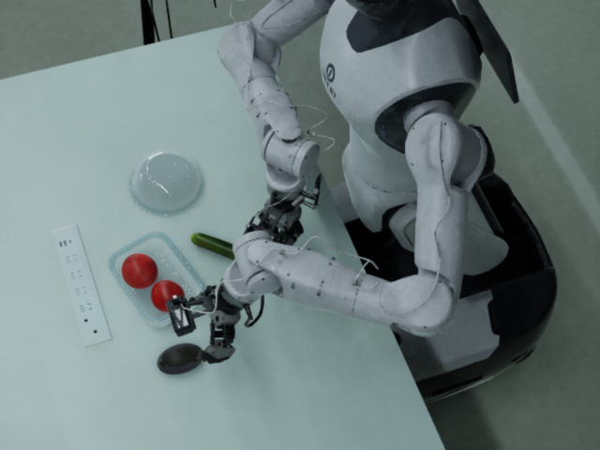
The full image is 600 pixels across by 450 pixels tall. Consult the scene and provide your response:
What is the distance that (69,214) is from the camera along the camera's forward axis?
2.51 metres

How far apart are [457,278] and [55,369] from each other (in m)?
0.87

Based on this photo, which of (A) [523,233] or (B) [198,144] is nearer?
(B) [198,144]

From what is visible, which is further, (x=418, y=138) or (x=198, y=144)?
(x=198, y=144)

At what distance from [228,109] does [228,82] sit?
0.261 ft

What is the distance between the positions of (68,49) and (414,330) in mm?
2156

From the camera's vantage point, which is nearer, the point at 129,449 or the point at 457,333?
the point at 129,449

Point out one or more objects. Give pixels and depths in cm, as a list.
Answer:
- clear round glass bowl [173, 188]: 248.6 cm
- red tomato [142, 270]: 236.6 cm
- green cucumber [218, 249]: 244.9 cm
- black oval dome [183, 359]: 229.9 cm

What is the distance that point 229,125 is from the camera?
104.70 inches

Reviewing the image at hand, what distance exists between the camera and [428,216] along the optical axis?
6.505 feet

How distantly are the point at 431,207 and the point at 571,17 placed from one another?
2177mm

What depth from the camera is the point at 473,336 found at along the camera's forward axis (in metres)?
2.86

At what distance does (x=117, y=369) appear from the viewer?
7.602 ft

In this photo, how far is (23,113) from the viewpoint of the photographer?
264.3 cm

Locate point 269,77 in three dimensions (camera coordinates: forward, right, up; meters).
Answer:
(2.334, -0.063, 0.306)

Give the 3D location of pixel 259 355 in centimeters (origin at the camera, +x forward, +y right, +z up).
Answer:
(235.1, -8.5, -27.3)

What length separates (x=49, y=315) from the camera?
2.37 m

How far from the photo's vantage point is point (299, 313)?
240.8cm
